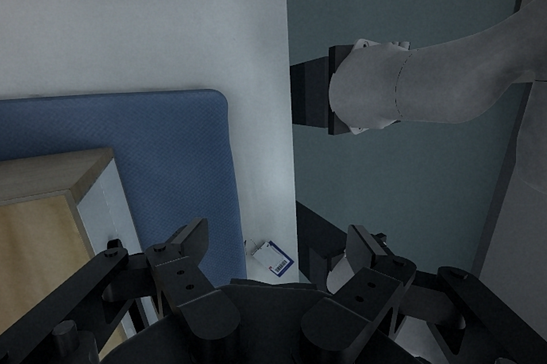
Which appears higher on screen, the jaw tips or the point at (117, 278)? the jaw tips
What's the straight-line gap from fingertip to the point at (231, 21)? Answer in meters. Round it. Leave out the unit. 0.39
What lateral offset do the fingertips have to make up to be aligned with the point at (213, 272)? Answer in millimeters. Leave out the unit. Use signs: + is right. -128
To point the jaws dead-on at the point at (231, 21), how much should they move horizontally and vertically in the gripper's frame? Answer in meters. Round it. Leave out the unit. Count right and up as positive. -0.08, 0.23
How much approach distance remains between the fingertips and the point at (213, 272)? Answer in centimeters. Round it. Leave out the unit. 27
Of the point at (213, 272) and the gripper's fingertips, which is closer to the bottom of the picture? the point at (213, 272)
